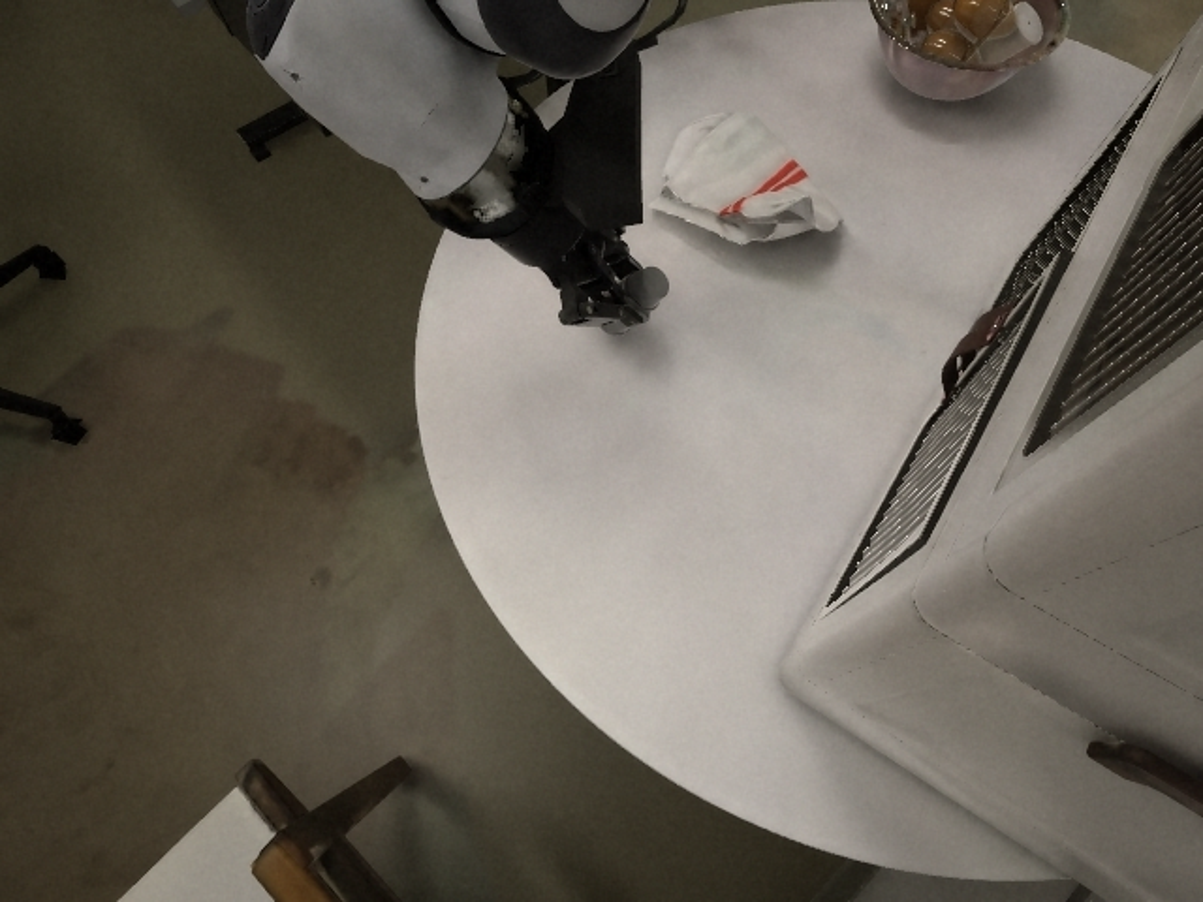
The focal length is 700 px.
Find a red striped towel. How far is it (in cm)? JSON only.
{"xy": [707, 162], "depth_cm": 70.3}
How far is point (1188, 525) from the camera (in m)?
0.159
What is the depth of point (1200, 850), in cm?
31.4
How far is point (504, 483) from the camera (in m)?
0.606
